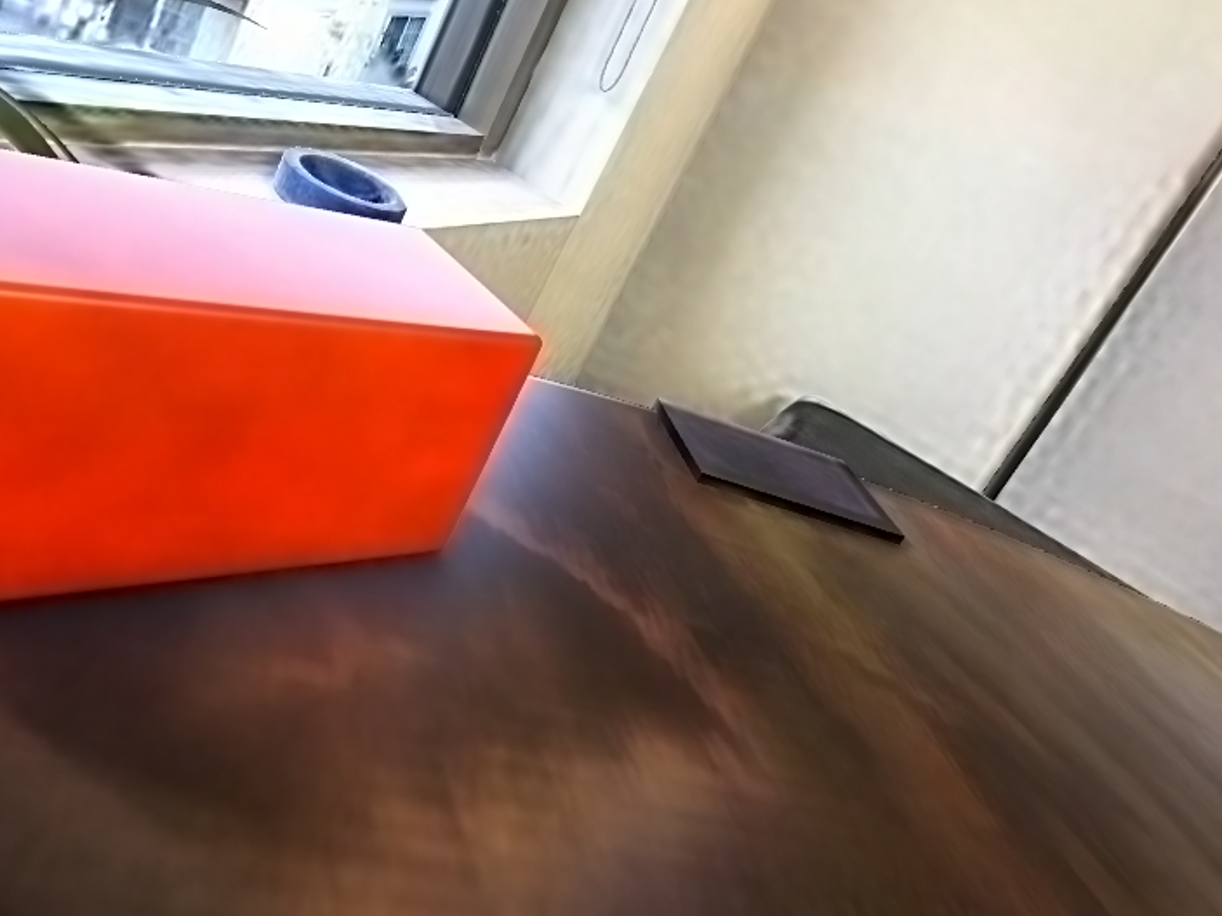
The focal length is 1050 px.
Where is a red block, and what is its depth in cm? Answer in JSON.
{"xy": [181, 329], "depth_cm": 8.8}
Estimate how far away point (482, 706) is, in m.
0.110
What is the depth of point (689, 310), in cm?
152.5
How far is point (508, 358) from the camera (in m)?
0.118
